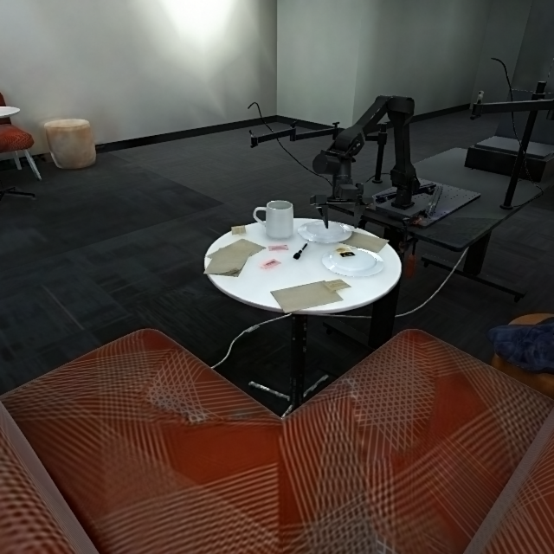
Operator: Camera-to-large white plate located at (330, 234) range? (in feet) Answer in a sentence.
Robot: Its depth is about 4.8 ft.
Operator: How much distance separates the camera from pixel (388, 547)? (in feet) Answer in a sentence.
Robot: The depth is 2.8 ft.
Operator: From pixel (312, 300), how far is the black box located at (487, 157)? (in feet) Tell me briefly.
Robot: About 4.7 ft.
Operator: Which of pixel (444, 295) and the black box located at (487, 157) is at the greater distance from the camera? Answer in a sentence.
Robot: Pixel (444, 295) is farther.
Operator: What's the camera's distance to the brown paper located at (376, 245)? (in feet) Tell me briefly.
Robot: Roughly 4.6 ft from the viewpoint.
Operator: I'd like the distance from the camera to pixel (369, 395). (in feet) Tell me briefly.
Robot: Close to 3.9 ft.
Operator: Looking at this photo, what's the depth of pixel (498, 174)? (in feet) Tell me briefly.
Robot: Roughly 6.6 ft from the viewpoint.
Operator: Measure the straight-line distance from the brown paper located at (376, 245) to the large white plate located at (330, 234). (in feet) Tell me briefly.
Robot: Estimated: 0.5 ft.
